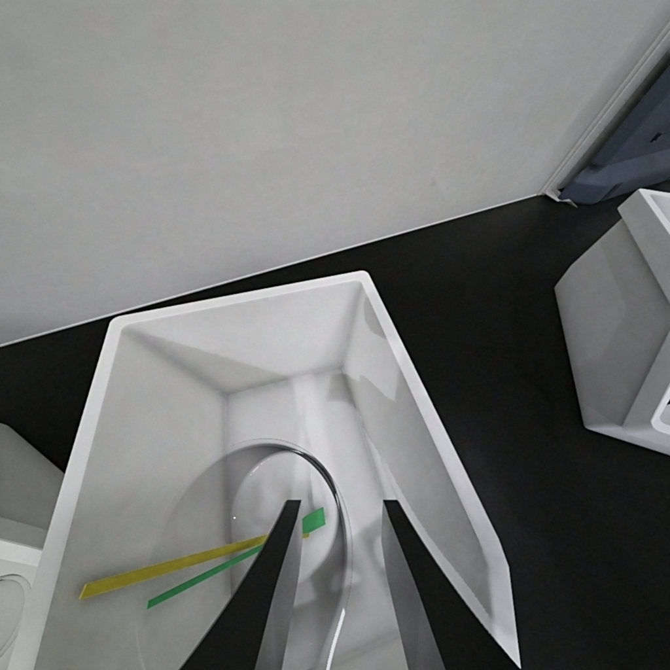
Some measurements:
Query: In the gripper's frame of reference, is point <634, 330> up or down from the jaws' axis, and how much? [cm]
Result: Up by 6.6 cm.
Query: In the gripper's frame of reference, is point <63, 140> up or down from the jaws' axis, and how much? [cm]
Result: Up by 20.2 cm.
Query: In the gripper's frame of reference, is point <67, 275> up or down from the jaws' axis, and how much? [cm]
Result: Up by 11.5 cm.
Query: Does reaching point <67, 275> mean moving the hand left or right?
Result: Left.
